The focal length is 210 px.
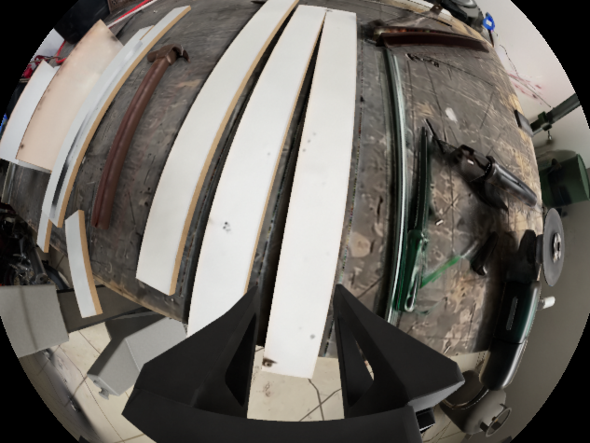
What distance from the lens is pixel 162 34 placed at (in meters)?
0.31

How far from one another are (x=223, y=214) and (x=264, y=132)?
0.11 metres

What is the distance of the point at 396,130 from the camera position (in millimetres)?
246

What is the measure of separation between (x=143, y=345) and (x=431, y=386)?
854mm

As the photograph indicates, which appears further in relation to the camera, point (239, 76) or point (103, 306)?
point (103, 306)

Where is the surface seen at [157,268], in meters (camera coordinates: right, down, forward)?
(-0.174, 0.059, 0.228)

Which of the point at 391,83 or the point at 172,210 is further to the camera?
the point at 391,83

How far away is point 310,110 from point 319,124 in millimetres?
24

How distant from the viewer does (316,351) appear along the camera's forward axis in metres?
0.21

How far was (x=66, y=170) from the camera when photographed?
25.2 centimetres

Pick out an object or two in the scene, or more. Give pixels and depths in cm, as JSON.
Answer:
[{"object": "angle grinder", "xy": [524, 273], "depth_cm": 17.8}, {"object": "long green screwdriver", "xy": [411, 270], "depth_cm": 21.5}, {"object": "long white strip", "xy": [228, 212], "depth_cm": 23.5}, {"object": "long thin strip", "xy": [394, 108], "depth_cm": 25.0}]

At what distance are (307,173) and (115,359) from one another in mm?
796

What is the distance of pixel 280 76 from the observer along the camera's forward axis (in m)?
0.26

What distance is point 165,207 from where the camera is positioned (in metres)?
0.24

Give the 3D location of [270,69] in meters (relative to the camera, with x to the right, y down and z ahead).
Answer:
(-0.036, -0.228, 0.262)

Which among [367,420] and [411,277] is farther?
[411,277]

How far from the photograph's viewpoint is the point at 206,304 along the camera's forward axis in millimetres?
222

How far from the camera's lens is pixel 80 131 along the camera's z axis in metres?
0.26
